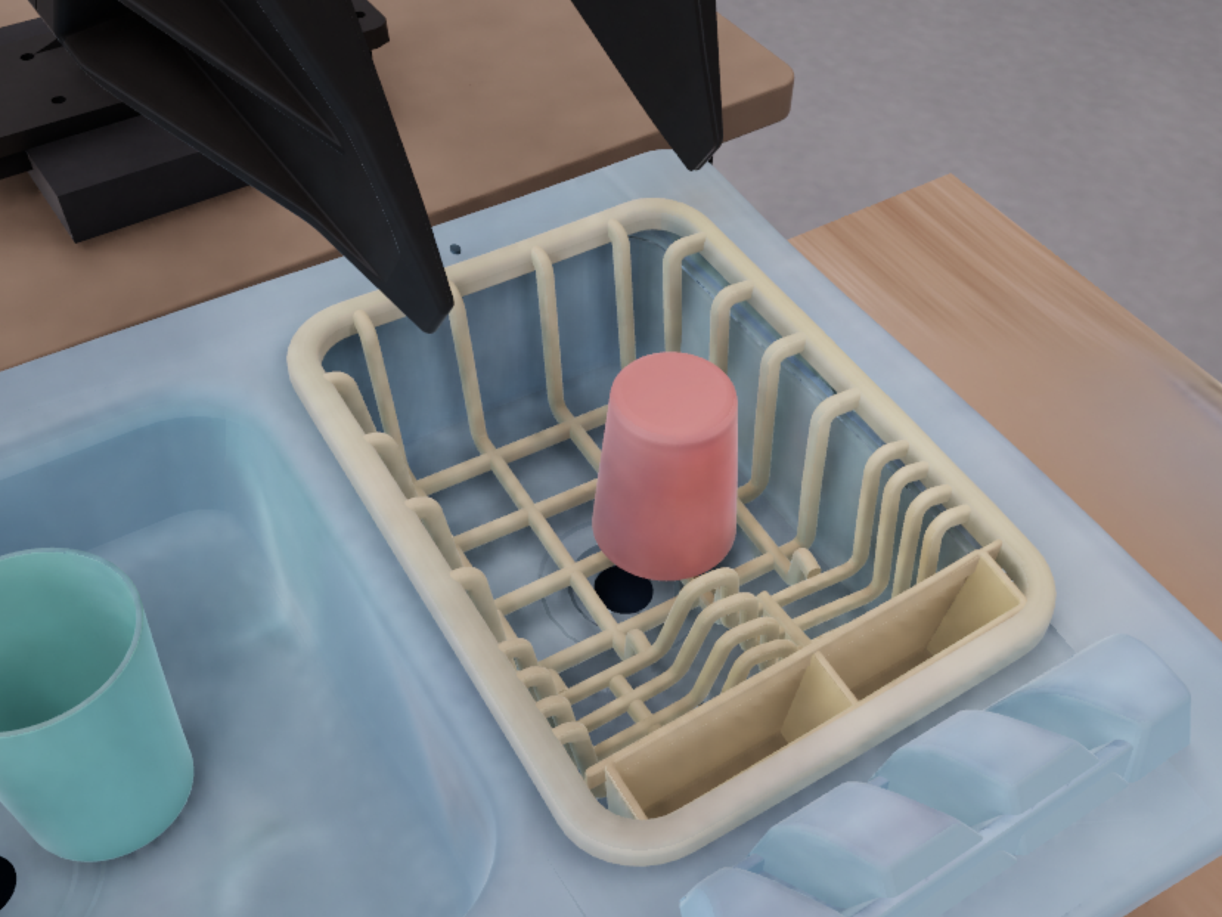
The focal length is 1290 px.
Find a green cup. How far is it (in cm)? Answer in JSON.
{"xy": [68, 681], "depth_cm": 31.7}
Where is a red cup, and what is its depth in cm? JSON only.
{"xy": [669, 483], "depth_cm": 33.9}
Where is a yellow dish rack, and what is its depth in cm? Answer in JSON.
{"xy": [964, 615], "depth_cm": 32.2}
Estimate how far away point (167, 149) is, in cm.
55.1
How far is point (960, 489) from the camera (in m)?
0.321
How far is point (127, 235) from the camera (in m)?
0.553
